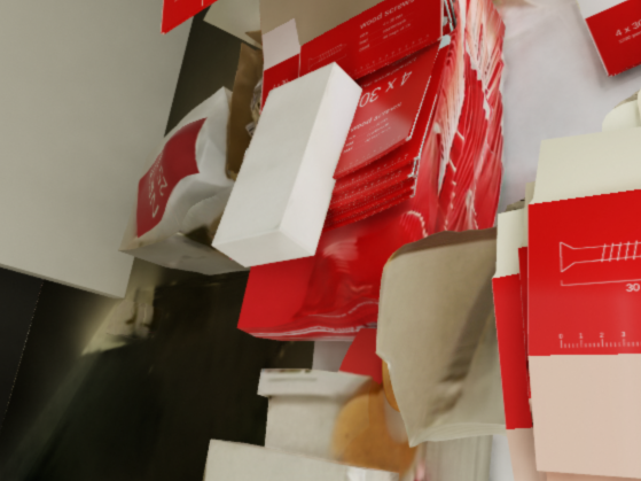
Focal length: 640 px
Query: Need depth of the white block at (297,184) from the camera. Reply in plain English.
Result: Close to 69.6 cm.
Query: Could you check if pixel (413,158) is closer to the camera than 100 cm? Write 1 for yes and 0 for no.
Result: 1
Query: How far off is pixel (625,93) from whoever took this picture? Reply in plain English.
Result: About 72.6 cm.
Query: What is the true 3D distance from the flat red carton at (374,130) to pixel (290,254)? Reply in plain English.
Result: Just about 16.8 cm.
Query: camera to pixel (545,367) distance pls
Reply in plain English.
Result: Its depth is about 34.0 cm.
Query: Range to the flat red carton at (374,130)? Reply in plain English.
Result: That's 72.3 cm.
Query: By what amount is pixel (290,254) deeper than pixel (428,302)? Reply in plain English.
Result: It's 19.0 cm deeper.
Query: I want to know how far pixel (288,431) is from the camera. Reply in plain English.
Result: Estimated at 74.4 cm.
